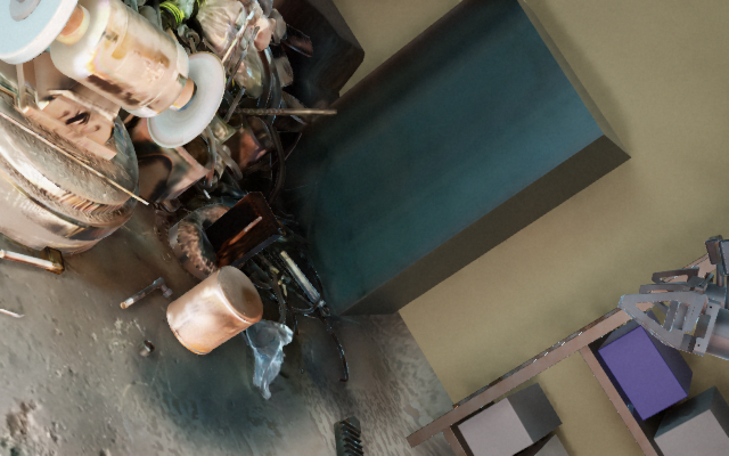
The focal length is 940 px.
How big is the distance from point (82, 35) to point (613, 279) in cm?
159.0

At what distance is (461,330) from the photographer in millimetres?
2698

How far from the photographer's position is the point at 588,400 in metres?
2.568

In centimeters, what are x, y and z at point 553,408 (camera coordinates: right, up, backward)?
(51.0, -48.8, -254.4)

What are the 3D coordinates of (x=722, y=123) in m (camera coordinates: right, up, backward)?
(0.924, 0.269, -2.425)

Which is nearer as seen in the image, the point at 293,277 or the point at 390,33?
the point at 293,277

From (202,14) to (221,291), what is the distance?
2.342 ft

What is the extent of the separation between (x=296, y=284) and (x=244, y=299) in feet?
1.740

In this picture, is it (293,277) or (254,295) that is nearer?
(254,295)

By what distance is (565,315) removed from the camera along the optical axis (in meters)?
2.586

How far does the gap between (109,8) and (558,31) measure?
144.3cm

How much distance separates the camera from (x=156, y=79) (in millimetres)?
1571

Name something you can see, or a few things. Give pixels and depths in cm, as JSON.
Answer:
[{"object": "round upturned tin", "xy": [236, 302], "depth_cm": 174.4}, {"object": "ridged bar", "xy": [346, 446], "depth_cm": 199.7}, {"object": "crumpled plastic sheet", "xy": [267, 334], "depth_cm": 199.0}, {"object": "bench grinder", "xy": [128, 65], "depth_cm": 152.7}, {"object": "rusty brown metal block", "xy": [235, 237], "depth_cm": 193.6}]

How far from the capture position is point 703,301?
1.046 meters

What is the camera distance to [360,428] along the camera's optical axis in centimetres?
208.1

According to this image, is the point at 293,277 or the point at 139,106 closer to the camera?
the point at 139,106

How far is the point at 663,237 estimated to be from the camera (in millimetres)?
2485

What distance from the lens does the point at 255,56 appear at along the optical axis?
222.5 cm
